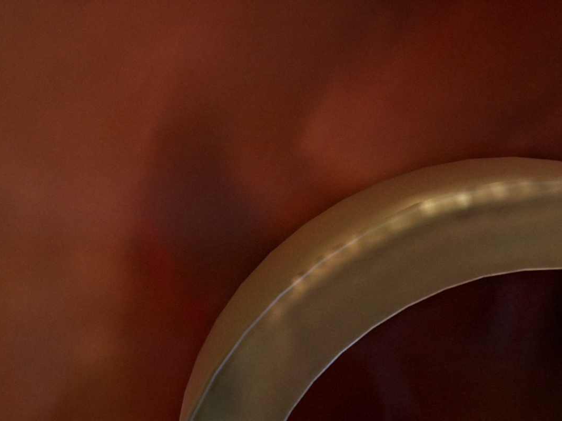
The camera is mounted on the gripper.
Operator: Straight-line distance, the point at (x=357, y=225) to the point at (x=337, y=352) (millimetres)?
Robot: 14
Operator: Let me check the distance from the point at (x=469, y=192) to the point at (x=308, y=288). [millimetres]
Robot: 19
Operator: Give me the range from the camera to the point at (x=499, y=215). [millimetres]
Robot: 64
